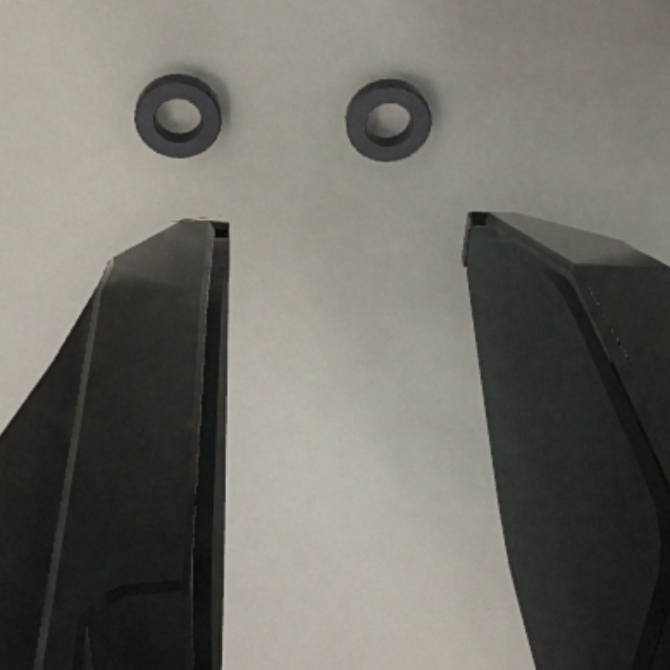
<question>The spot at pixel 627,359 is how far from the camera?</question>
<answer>Maybe 2.8in.</answer>
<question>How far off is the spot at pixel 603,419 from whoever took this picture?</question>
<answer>2.8in or so.</answer>
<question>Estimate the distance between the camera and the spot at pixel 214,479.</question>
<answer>Maybe 2.5in.</answer>
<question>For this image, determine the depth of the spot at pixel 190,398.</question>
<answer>Approximately 2.7in.</answer>
